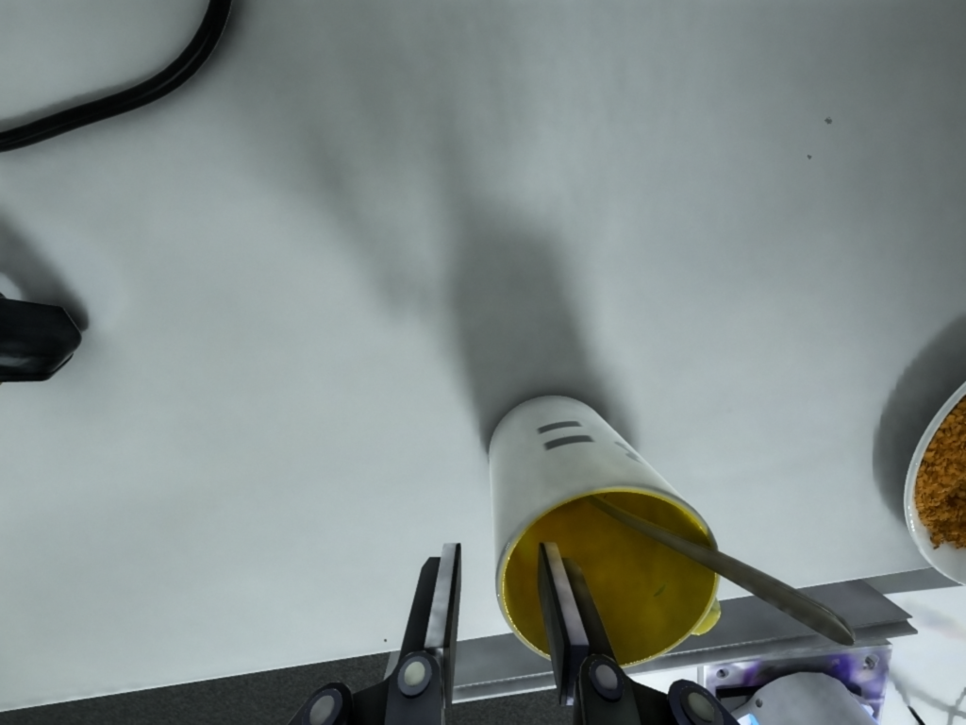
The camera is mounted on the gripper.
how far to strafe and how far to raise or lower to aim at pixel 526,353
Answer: About 0.8 inches to the right and 2.7 inches up.
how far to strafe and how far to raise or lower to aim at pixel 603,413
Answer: About 2.9 inches to the right and 1.1 inches up.
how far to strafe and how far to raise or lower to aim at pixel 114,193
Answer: About 8.4 inches to the left and 6.3 inches up.
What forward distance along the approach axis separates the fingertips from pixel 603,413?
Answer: Pixel 603,413: 3.4 inches.
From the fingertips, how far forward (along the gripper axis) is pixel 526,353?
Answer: Approx. 3.4 inches.
